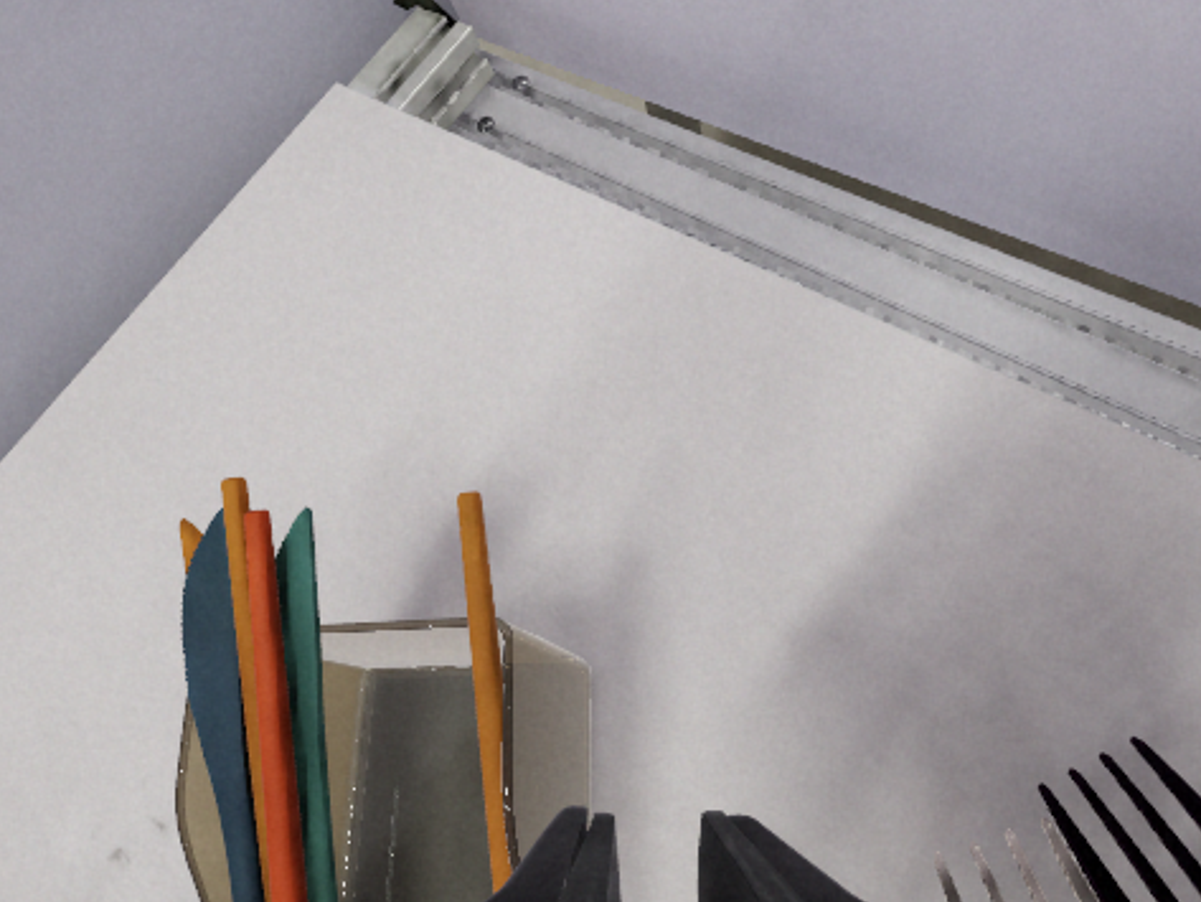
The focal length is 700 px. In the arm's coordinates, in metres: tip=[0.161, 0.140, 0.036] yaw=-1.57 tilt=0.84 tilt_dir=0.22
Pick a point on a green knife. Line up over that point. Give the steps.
Green knife: pixel (303, 575)
Going straight down, the gripper lands at: (726, 758)
Offset right in the picture ≈ -0.084 m
Offset up in the picture ≈ 0.040 m
Picture right, in the arm's axes = (cos(yaw), sin(yaw)) = (cos(-1.57), sin(-1.57)) = (0.001, -1.000)
Picture up, in the arm's axes = (-sin(yaw), cos(yaw)) = (1.000, 0.001)
Move = offset right * picture right + offset up * picture up = -0.084 * (0.001, -1.000) + 0.040 * (1.000, 0.001) = (0.040, 0.084) m
Target = tip + move = (0.161, 0.140) + (0.040, 0.084) = (0.201, 0.224) m
Distance to move = sqrt(0.040^2 + 0.084^2) = 0.093 m
Lined up before moving (within 0.02 m)? 0.093 >= 0.02, so no
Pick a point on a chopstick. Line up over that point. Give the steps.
Chopstick: pixel (488, 654)
Going straight down, the gripper lands at: (726, 758)
Offset right in the picture ≈ -0.041 m
Offset up in the picture ≈ 0.023 m
Picture right, in the arm's axes = (cos(yaw), sin(yaw)) = (cos(-1.57), sin(-1.57)) = (0.001, -1.000)
Picture up, in the arm's axes = (-sin(yaw), cos(yaw)) = (1.000, 0.001)
Move = offset right * picture right + offset up * picture up = -0.041 * (0.001, -1.000) + 0.023 * (1.000, 0.001) = (0.023, 0.041) m
Target = tip + move = (0.161, 0.140) + (0.023, 0.041) = (0.184, 0.181) m
Distance to move = sqrt(0.023^2 + 0.041^2) = 0.047 m
Lined up before moving (within 0.02 m)? 0.047 >= 0.02, so no
